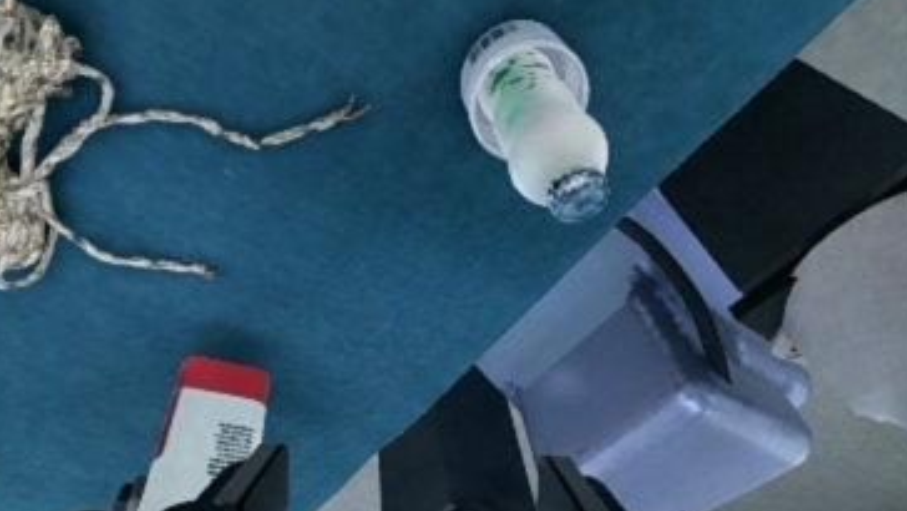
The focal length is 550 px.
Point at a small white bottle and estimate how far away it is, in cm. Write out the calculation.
Pixel: (522, 90)
Opposite edges: (501, 147), (575, 102)
Size in pixels = √((575 - 501)² + (147 - 102)²) = 87 px
True size ≈ 3.4 cm
Depth = focal length · true size / size in pixels = 550 · 3.4 / 87 = 21.5 cm
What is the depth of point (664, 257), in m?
0.505
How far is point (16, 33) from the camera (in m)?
0.222
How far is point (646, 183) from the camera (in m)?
0.337
